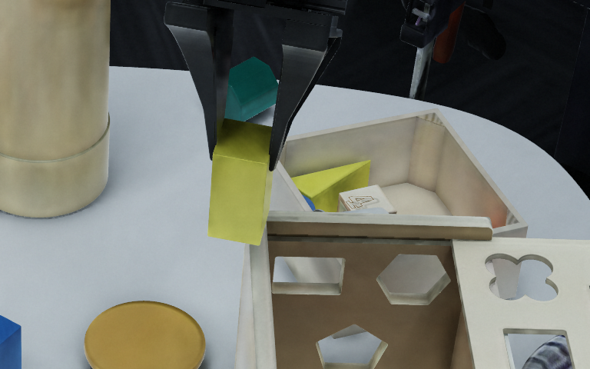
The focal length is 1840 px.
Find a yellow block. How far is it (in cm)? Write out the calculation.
Location: (228, 211)
Opposite edges: (235, 241), (247, 122)
Size in the image = √((247 - 235)² + (241 - 122)²) = 120 px
True size ≈ 6.6 cm
Distance from the camera = focal length · true size / size in the image = 1840 · 6.6 / 120 = 101.2 cm
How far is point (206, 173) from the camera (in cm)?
128.9
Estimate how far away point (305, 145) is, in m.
1.23
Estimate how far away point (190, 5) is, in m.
0.86
